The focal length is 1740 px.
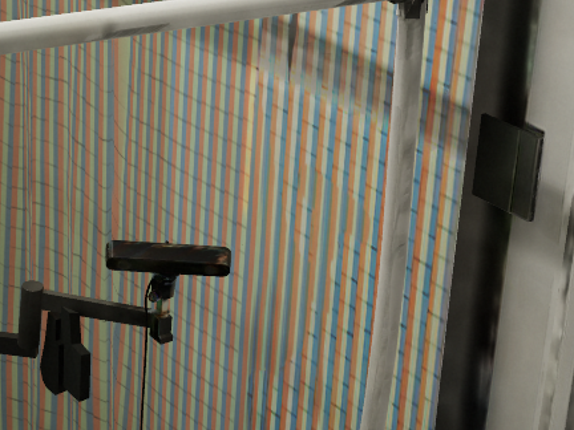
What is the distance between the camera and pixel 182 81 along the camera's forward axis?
289.8 cm

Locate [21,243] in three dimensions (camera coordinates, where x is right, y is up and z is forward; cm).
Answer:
(-54.3, -5.8, 355.6)

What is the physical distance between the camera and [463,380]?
2572 millimetres

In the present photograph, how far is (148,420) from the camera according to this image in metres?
3.223

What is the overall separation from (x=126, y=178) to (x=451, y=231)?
2.890ft

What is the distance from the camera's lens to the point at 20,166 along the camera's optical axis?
3492mm

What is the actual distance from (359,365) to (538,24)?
0.616 meters

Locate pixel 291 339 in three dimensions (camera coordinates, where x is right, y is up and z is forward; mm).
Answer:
(7, -197, 2767)

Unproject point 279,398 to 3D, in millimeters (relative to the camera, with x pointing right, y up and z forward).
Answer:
(-12, -299, 2829)

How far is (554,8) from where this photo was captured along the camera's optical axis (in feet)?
7.465

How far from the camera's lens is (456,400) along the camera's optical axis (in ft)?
8.509

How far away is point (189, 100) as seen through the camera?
113.82 inches

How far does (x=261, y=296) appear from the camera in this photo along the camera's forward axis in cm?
281.9

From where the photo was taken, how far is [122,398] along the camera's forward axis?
10.742ft
